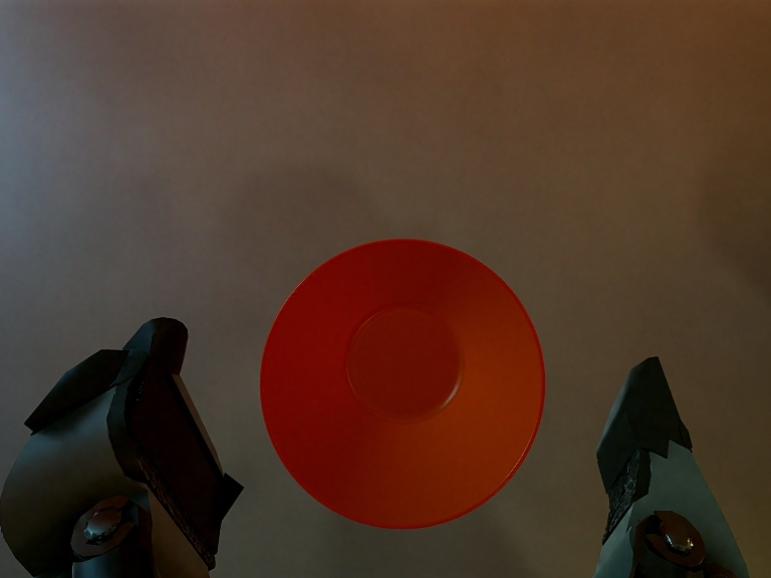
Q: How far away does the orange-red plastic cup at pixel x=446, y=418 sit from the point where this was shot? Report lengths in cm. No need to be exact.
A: 19
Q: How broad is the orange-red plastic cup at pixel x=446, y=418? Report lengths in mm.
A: 82
